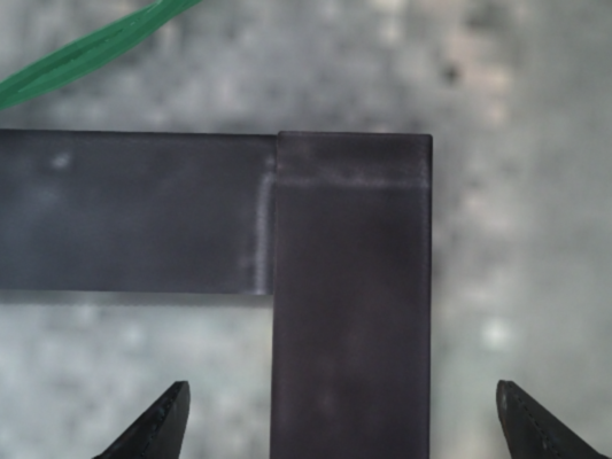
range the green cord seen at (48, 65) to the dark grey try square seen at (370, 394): 104mm
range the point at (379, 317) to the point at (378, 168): 32mm
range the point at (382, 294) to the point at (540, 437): 44mm
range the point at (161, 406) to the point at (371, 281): 49mm
